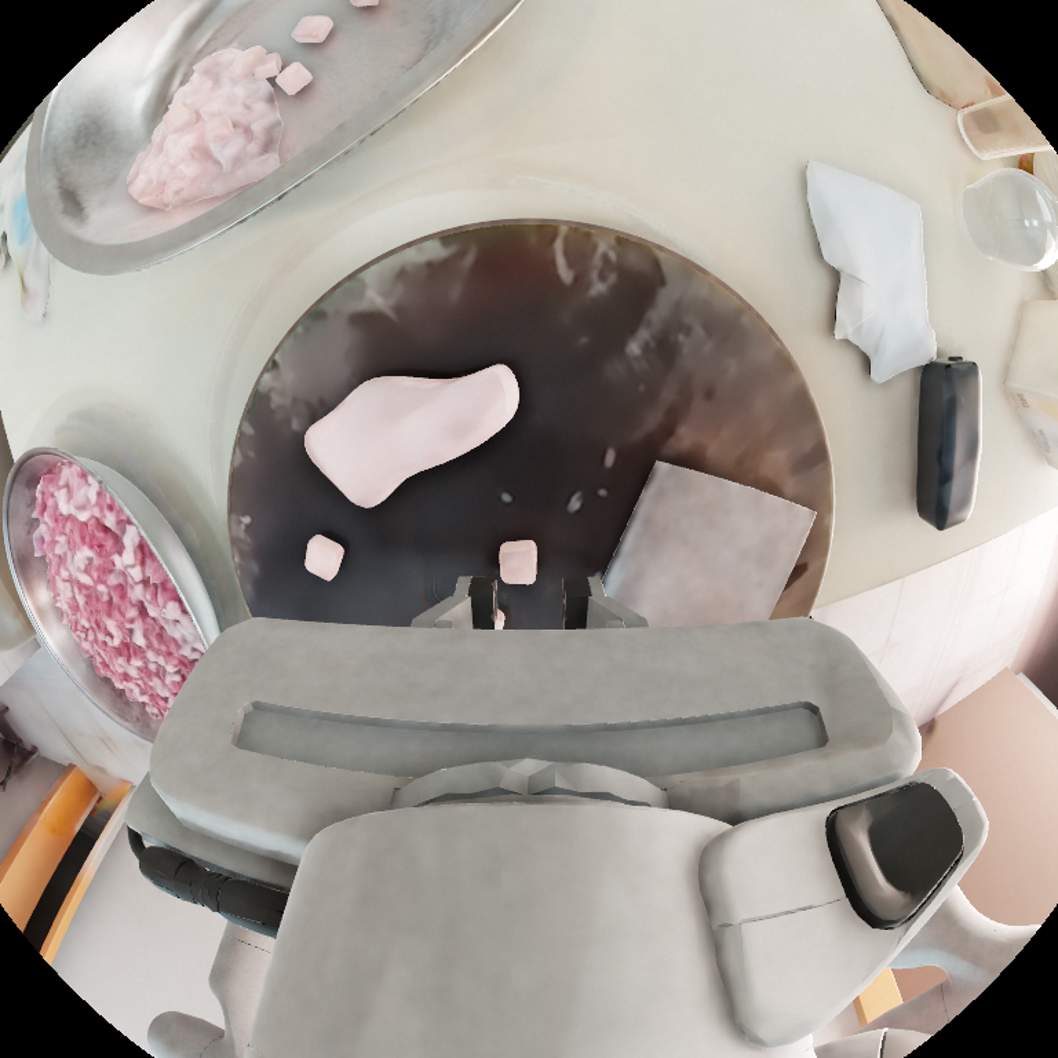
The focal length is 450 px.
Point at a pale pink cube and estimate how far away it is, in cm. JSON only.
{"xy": [518, 561], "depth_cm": 18.5}
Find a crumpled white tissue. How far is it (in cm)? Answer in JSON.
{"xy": [876, 240], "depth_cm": 15.4}
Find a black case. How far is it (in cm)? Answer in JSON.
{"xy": [959, 460], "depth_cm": 18.4}
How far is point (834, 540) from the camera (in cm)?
23.7
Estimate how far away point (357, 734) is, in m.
0.089
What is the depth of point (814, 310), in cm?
18.4
